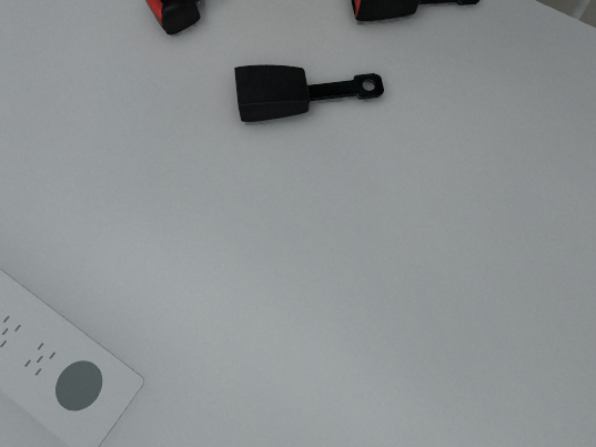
Compute the depth of the spot at x=135, y=283 in camera coordinates. Answer in a sentence.
The camera sees the spot at x=135, y=283 at a depth of 32.3 cm.
Depth of the black buckle receiver at x=268, y=88 from the viewer? Answer in a sentence.
The black buckle receiver at x=268, y=88 has a depth from the camera of 33.6 cm.
Is it more than 20 cm from the camera to the black buckle tongue clip at x=181, y=4?
Yes
how far away is the spot at x=67, y=12 from the camera in this shot
Answer in a sentence.
Relative to the camera, the spot at x=67, y=12 sits at a depth of 40.9 cm.
distance from the black buckle receiver at x=268, y=88 to the black buckle tongue clip at x=181, y=4? Answer in a sentence.
A string stretched from the black buckle receiver at x=268, y=88 to the black buckle tongue clip at x=181, y=4 would measure 14.7 cm.
What's the z-distance of the spot at x=236, y=112 from the camera? Answer in a sentence.
Measured from the camera, the spot at x=236, y=112 is 36.7 cm away.
